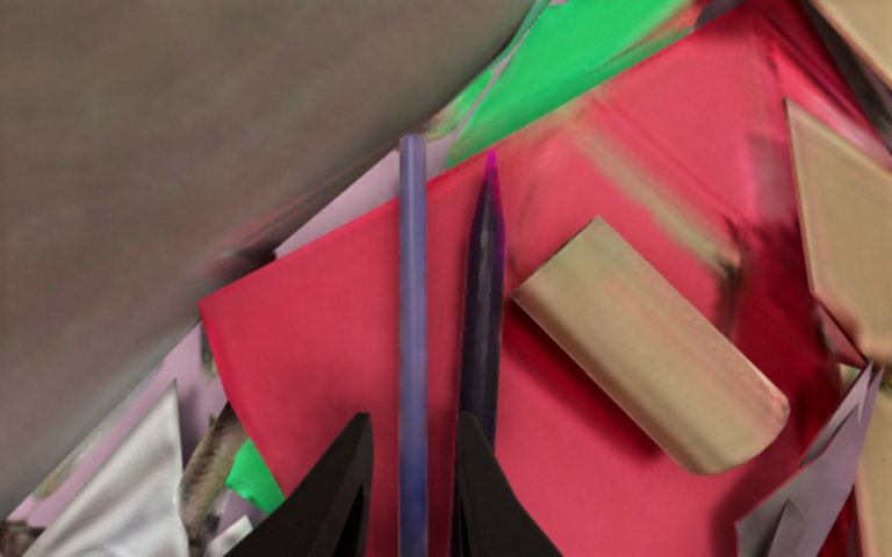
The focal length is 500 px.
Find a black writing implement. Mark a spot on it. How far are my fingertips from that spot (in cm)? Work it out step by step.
Where the fingertips would meet: pixel (415, 431), depth ~ 11.4 cm
Black writing implement: pixel (486, 283), depth ~ 13.7 cm
Ahead = object depth - fingertip depth = 13.7 - 11.4 = 2.3 cm
Right of the fingertips ~ 1.8 cm
Down from the fingertips ~ -3.4 cm
Total distance = sqrt(ahead**2 + right**2 + down**2) = sqrt(2.3**2 + 1.8**2 + (-3.4)**2) = 4.5 cm
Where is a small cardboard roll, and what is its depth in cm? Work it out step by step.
Location: (706, 382)
Edges: (554, 253), (755, 454)
Apparent size = sqrt((755 - 554)**2 + (454 - 253)**2) = 284 px
Physical size ~ 6.9 cm
Depth = focal length * physical size / apparent size = 500 * 6.9 / 284 = 12.1 cm
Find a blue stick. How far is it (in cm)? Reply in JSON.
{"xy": [415, 346], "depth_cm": 13.7}
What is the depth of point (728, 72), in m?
0.175
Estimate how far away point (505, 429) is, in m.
0.154
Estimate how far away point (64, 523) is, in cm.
14.3
